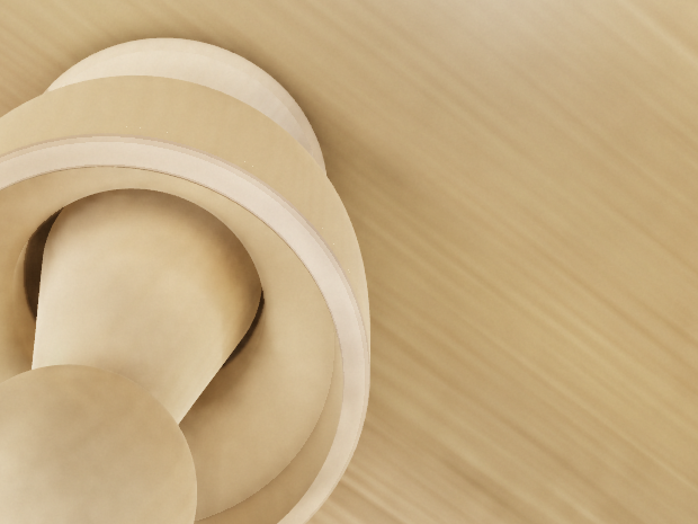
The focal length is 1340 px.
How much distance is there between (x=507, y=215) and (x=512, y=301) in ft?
0.041

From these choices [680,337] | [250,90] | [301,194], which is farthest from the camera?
[680,337]

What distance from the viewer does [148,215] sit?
136 mm

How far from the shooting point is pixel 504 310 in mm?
185

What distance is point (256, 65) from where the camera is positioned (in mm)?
170

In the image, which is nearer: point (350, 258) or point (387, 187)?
point (350, 258)

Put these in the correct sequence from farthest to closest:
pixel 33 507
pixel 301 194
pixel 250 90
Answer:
pixel 250 90
pixel 301 194
pixel 33 507

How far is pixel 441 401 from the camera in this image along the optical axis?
0.623 feet

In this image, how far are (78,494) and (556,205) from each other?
101mm

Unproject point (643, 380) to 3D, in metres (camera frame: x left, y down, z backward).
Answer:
(-0.041, 0.017, -0.190)

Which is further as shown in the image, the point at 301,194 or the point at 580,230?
the point at 580,230

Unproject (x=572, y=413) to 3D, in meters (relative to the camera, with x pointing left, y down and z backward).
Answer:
(-0.032, 0.021, -0.191)

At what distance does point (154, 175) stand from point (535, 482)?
89 millimetres

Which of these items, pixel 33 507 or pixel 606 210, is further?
pixel 606 210

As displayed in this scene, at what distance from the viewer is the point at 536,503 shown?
19.6 centimetres

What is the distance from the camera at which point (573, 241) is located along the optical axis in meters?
0.182

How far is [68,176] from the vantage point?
129 millimetres

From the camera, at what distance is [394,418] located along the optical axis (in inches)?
7.50

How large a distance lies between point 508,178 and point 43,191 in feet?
0.231

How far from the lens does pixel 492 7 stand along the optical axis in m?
0.170

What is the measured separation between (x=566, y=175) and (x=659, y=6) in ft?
0.080

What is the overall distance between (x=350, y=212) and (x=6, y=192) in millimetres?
62

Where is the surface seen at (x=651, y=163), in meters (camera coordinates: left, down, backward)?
(-0.040, -0.013, -0.178)
